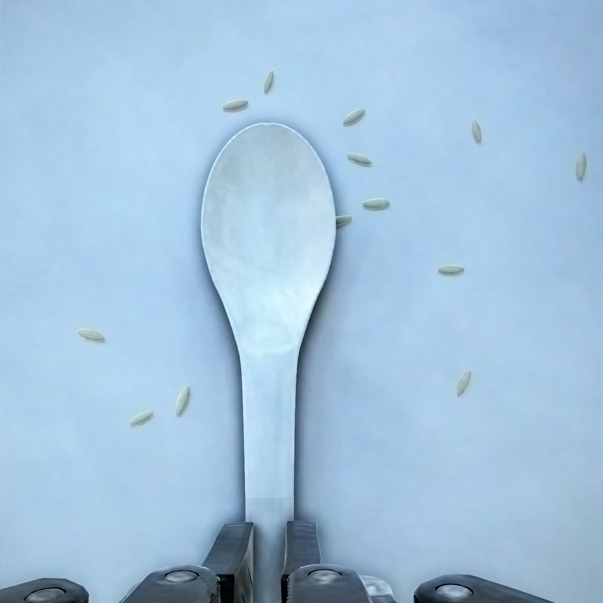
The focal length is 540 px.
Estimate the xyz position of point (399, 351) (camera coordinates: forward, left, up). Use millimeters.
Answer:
(144, -26, -13)

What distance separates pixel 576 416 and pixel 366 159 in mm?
89

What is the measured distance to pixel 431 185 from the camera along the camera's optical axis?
0.510ft

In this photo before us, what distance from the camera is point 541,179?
15.6 centimetres

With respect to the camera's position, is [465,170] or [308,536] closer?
[308,536]

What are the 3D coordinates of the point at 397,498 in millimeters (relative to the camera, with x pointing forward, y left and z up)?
(136, -24, -49)

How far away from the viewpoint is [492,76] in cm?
16.4

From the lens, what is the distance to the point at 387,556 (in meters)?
0.133

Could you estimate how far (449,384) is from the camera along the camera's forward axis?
142mm

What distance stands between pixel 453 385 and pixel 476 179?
6.0 centimetres

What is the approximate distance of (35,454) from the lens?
138 mm

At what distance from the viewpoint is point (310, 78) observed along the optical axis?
163mm

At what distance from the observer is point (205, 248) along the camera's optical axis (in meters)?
0.137

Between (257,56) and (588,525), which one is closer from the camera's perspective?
(588,525)

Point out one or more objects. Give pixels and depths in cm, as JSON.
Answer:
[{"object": "white spoon", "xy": [267, 267], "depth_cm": 14.4}]

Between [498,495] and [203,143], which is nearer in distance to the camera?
[498,495]

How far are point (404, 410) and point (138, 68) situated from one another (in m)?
0.126

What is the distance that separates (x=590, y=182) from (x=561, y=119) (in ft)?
0.068
